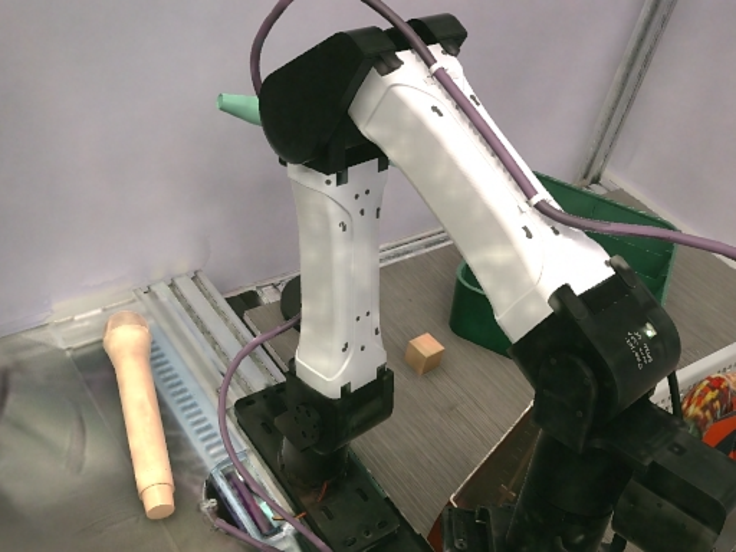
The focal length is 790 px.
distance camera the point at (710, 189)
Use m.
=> 1.213 meters or so.
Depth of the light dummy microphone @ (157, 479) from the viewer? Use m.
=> Maybe 0.699 meters.
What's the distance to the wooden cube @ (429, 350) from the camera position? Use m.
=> Close to 0.890 meters.
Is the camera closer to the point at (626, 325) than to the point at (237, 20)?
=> Yes.
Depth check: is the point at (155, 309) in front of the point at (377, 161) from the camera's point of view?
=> No.
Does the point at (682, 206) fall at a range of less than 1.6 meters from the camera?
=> Yes.
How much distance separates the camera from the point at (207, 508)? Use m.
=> It's 0.728 meters away.
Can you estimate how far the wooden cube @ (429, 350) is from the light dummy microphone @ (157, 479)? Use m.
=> About 0.333 meters, straight-line.
